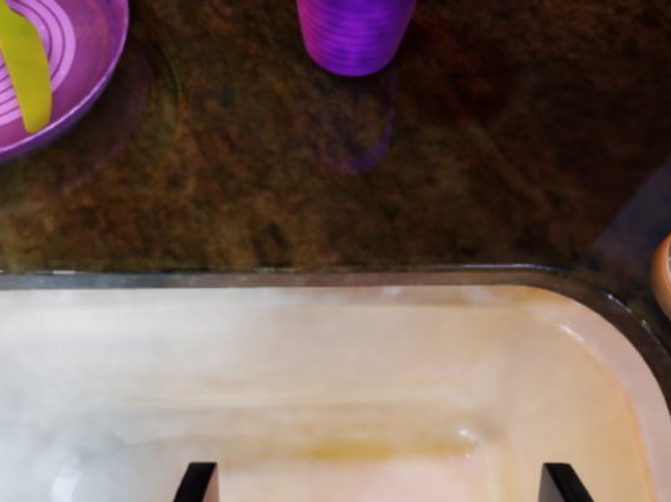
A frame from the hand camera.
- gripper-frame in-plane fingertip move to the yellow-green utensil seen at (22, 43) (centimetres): left: 18.7 / up: 12.4
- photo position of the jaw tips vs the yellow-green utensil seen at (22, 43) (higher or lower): lower
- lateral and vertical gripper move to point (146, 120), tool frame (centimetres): left: 11.8 / up: 8.3
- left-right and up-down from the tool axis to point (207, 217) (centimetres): left: 7.9 / up: 3.6
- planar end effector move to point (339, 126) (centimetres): left: 1.1 / up: 7.9
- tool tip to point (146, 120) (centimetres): 24.3
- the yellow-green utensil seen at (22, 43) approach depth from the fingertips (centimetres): 20.7
